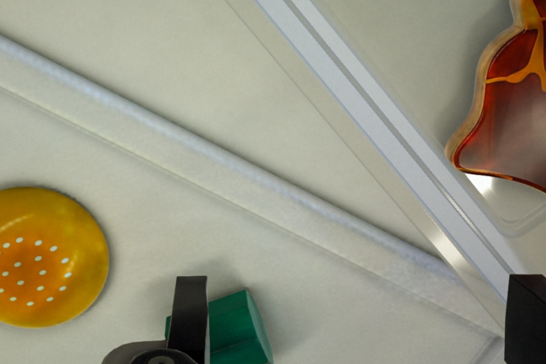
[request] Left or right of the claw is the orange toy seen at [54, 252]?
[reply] Left
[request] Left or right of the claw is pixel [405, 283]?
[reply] Right
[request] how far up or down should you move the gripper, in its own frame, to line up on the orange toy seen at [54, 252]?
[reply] Down 38 mm
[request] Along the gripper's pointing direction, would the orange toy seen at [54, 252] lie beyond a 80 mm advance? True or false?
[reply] True
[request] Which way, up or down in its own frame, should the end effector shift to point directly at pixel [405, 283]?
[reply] Down
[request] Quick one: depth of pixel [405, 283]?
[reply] 319 mm
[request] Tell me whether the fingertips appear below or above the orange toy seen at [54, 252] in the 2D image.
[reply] Below
